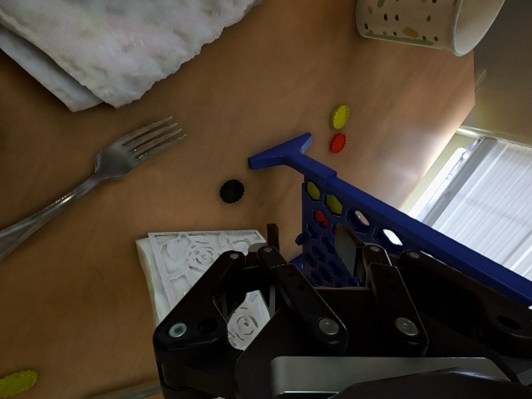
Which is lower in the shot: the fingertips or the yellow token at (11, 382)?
the yellow token at (11, 382)
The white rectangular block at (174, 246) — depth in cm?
23.5
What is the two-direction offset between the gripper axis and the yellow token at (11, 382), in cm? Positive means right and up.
-29.8, -17.5
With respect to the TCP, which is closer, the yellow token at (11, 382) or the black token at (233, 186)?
black token
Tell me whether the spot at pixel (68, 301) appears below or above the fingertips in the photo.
below
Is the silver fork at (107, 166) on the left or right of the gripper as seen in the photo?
left
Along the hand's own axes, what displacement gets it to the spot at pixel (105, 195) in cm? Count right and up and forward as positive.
-17.4, +2.2, +3.6
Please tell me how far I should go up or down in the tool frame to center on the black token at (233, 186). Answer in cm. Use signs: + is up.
+1.4
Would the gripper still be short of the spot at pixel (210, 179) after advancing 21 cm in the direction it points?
no
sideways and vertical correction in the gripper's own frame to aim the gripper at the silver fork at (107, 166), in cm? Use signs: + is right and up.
-16.2, +4.9
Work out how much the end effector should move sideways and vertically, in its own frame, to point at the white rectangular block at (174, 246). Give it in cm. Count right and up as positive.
-12.9, -4.1
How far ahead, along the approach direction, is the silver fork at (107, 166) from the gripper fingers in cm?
2.9
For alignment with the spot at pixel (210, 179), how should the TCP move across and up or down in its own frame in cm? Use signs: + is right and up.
-9.3, +2.5
